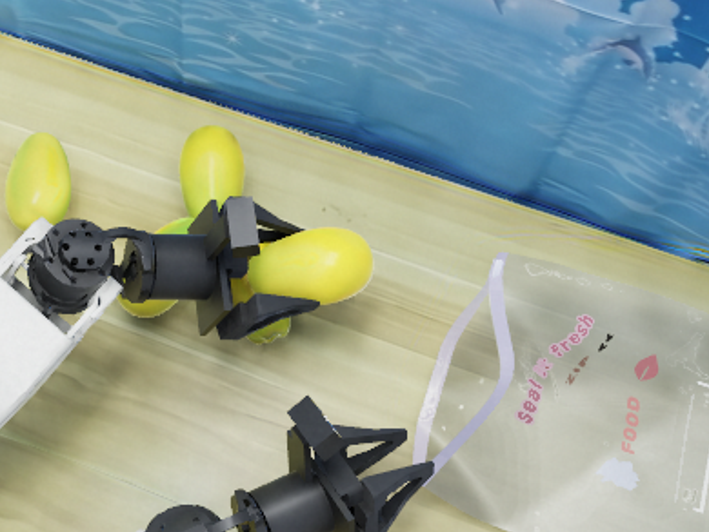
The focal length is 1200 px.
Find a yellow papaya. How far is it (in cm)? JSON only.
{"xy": [326, 251], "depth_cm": 104.5}
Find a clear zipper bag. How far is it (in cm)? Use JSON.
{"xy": [631, 454], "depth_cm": 111.9}
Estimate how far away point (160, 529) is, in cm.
95.5
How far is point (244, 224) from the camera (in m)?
0.965
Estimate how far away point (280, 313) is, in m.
1.060
